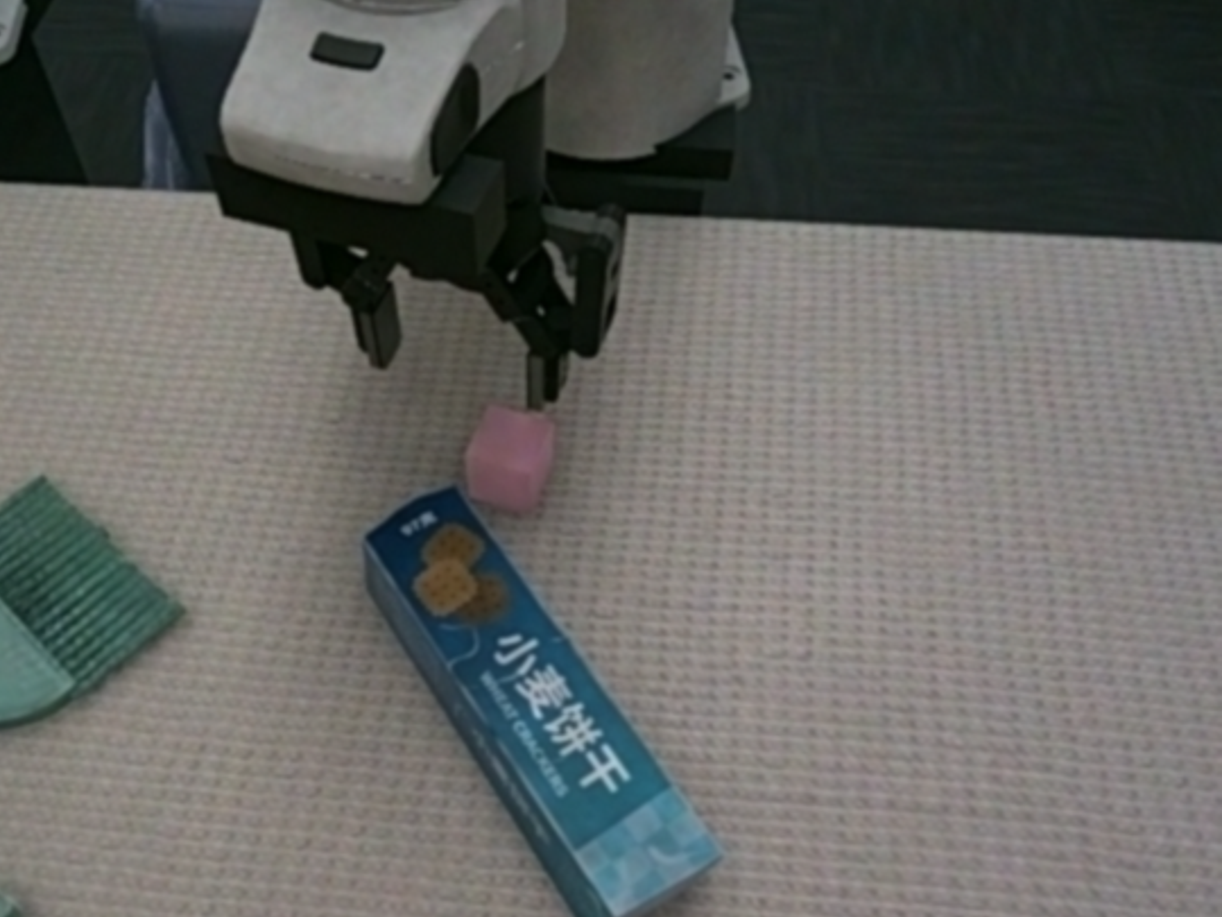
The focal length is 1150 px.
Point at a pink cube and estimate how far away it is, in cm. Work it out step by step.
Position in the image: (519, 469)
Edges: (496, 504), (522, 412)
Size in the image = √((522 - 496)² + (504 - 412)²) = 96 px
True size ≈ 4.9 cm
Distance from the camera = focal length × true size / size in the image = 1150 × 4.9 / 96 = 58.7 cm
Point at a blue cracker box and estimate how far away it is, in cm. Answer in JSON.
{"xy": [594, 816], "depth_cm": 45.7}
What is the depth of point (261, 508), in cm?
59.4
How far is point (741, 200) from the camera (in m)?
1.778
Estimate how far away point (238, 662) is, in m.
0.546
